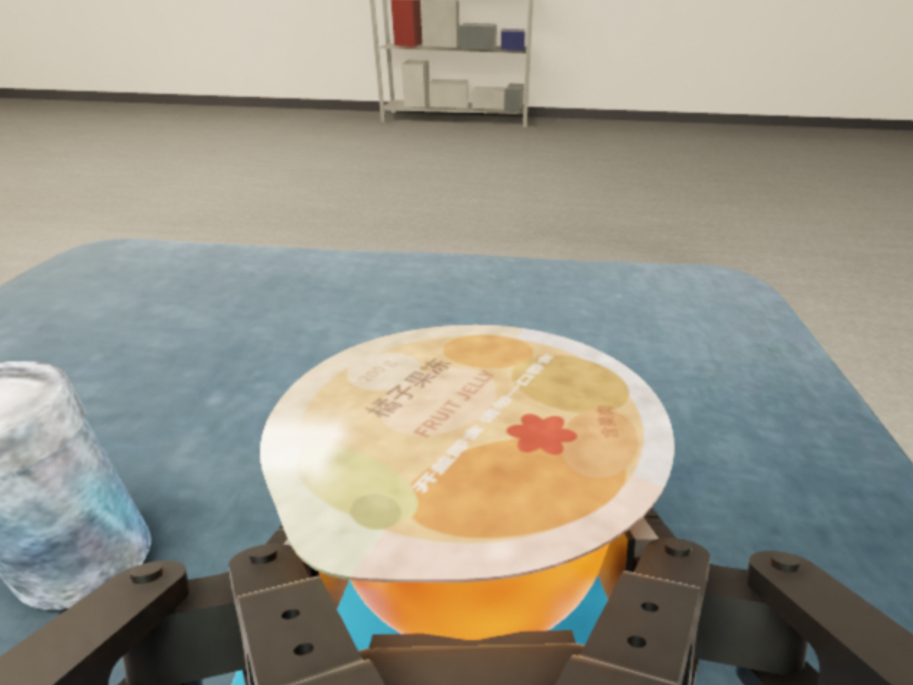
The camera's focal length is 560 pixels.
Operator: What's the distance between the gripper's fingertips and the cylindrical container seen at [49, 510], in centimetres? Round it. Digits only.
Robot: 18
